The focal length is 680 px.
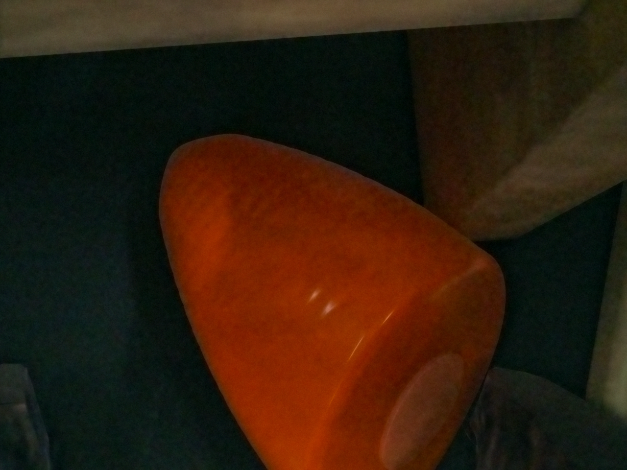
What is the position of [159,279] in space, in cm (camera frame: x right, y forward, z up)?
(-2.1, 9.4, -0.6)

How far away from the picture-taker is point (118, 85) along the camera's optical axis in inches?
3.89

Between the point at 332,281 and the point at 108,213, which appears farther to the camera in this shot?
the point at 108,213

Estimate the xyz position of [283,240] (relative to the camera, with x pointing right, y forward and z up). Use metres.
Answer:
(-0.003, 0.066, -0.001)

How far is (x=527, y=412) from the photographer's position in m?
0.068

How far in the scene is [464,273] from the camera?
0.066 metres

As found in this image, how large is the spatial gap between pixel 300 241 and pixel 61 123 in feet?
0.166

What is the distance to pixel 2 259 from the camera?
9.5 cm

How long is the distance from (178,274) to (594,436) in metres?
0.045

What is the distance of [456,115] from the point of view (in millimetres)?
71

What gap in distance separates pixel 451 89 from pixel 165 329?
0.162ft

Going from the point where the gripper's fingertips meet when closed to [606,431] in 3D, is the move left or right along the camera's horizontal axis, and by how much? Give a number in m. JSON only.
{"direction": "right", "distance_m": 0.034}

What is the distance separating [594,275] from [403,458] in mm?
39

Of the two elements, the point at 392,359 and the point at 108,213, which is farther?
the point at 108,213

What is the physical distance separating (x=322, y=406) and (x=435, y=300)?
0.015 meters

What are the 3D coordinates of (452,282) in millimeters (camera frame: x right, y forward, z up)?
(13, 65, -5)

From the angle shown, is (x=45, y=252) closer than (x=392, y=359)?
No

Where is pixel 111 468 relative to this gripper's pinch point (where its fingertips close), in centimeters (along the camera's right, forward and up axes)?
(-2.0, 0.3, -1.0)

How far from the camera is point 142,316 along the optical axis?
0.093m

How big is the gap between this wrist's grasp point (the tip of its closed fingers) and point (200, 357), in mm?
11

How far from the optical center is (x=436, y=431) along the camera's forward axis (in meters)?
0.080

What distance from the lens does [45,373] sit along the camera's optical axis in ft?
0.302

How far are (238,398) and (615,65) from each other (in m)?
0.047

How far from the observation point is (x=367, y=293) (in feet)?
0.202
